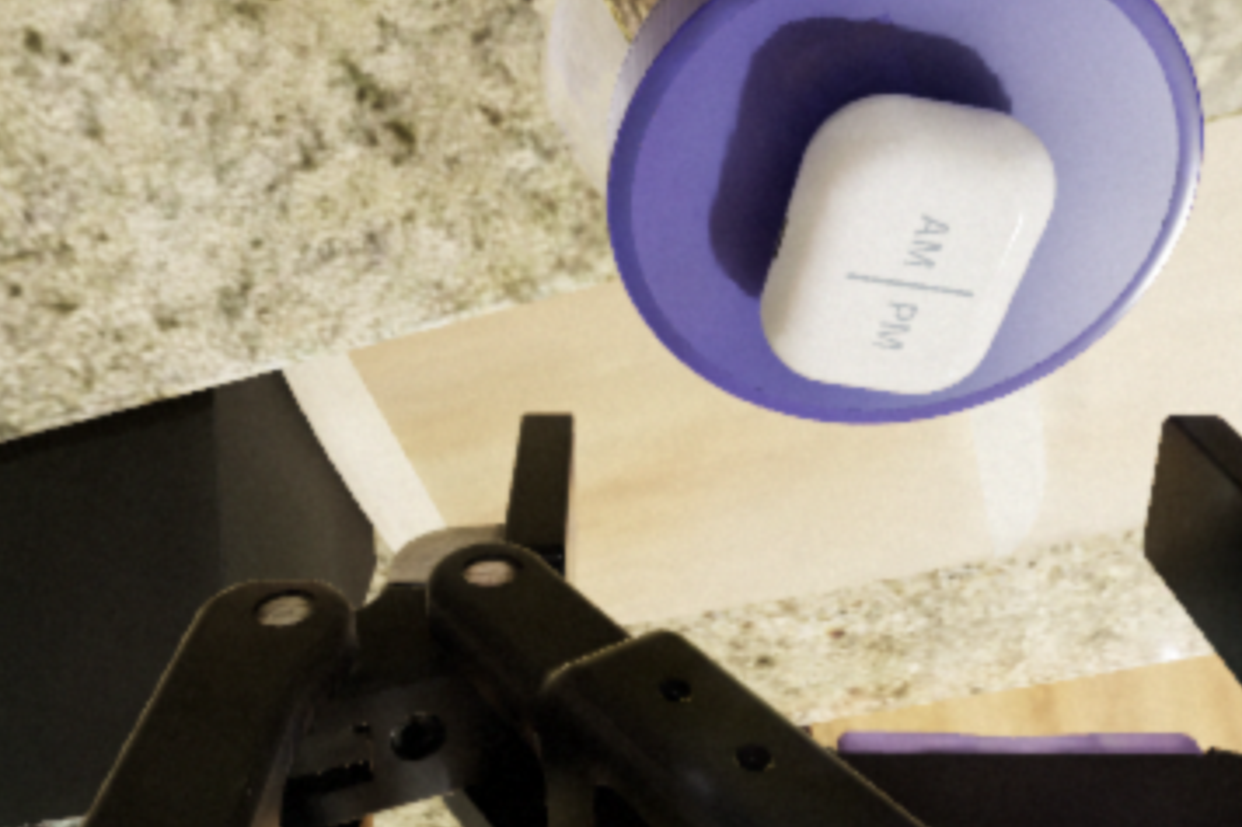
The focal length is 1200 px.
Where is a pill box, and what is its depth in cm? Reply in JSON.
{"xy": [919, 298], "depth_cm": 21.8}
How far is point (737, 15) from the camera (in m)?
0.208
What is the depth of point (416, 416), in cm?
61.6
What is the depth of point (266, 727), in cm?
9.5
